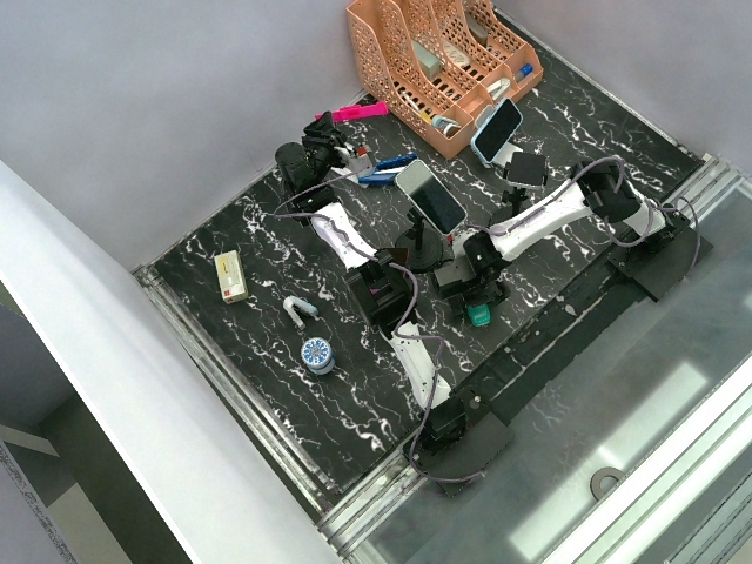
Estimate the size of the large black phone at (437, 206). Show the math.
True size ≈ 15.2 cm
Endpoints: (404, 168), (457, 228)
Size in pixels = √((457 − 404)² + (228 − 168)²) = 80 px
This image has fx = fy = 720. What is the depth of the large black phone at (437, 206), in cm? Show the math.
Depth = focal length × true size ÷ size in pixels = 720 × 15.2 ÷ 80 = 136.8 cm
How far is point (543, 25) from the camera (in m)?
1.827
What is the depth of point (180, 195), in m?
1.644
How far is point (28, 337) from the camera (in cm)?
163.7
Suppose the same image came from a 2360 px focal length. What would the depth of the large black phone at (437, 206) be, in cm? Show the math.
Depth = focal length × true size ÷ size in pixels = 2360 × 15.2 ÷ 80 = 448.4 cm
